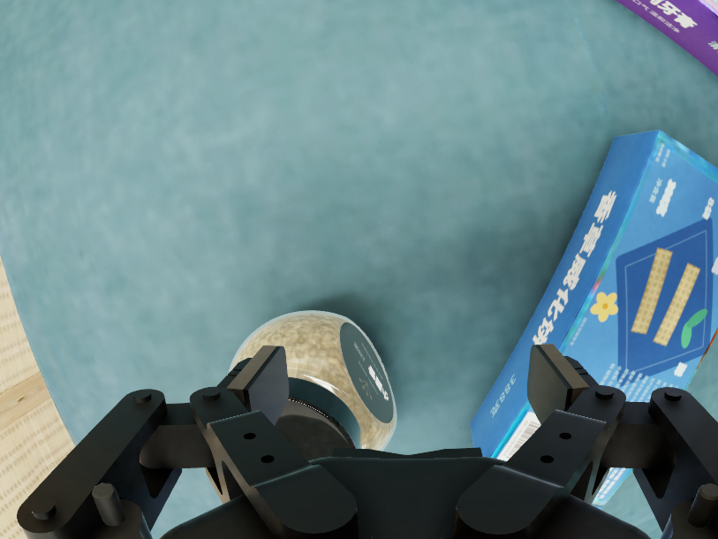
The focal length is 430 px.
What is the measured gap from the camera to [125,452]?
0.259ft

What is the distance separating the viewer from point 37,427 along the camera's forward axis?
0.706m

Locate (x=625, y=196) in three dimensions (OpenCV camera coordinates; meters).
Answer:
(0.136, -0.035, 0.187)

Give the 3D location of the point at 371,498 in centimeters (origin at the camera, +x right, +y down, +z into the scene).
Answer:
(0.2, 4.1, 7.0)

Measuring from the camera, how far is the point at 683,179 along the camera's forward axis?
6.81 inches

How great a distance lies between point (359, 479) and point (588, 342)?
0.170m

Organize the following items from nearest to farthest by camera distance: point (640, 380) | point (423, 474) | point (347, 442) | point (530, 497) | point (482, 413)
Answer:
point (530, 497), point (423, 474), point (347, 442), point (640, 380), point (482, 413)

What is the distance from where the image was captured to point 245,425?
0.084m

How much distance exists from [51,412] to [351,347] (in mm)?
904

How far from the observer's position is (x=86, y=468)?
0.069 metres

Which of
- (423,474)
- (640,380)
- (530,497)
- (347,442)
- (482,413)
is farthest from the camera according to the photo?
(482,413)

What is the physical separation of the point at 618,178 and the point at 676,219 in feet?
0.134

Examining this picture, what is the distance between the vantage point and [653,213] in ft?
0.589

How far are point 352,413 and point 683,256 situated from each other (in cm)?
18.7

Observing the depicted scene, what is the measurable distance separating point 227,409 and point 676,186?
0.723 ft

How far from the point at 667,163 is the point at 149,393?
0.237m

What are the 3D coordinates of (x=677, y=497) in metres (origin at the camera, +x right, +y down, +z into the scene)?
(0.067, 0.052, 0.066)

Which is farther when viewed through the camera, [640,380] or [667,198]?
[640,380]

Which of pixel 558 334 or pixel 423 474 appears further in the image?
pixel 558 334

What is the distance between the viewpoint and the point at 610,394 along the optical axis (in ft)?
0.299

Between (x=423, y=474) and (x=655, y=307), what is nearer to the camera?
(x=423, y=474)

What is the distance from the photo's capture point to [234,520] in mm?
63

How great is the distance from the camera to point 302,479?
0.064 m
